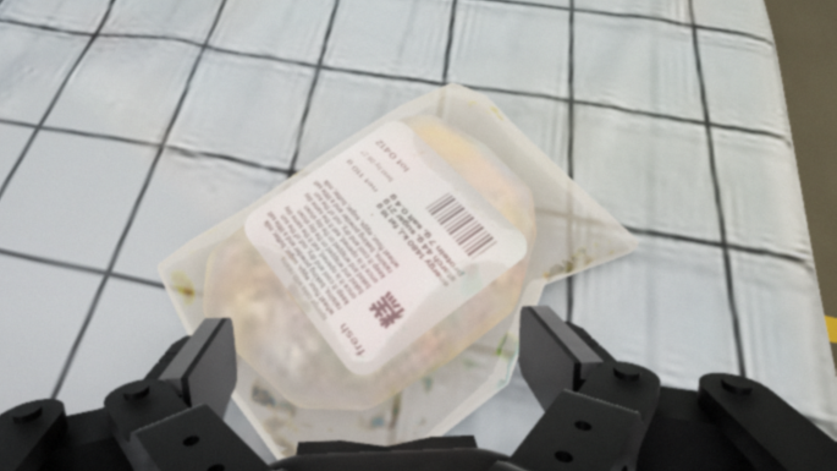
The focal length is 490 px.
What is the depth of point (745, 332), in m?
0.170
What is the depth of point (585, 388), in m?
0.097
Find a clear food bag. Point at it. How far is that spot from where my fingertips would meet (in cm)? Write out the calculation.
Where the fingertips would meet: pixel (376, 333), depth ≈ 15.2 cm
Clear food bag: pixel (407, 311), depth ≈ 14.4 cm
Ahead = object depth − fingertip depth = 14.4 − 15.2 = -0.8 cm
Right of the fingertips ≈ 0.9 cm
Down from the fingertips ≈ -0.8 cm
Total distance = √(ahead² + right² + down²) = √((-0.8)² + 0.9² + (-0.8)²) = 1.4 cm
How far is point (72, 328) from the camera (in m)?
0.174
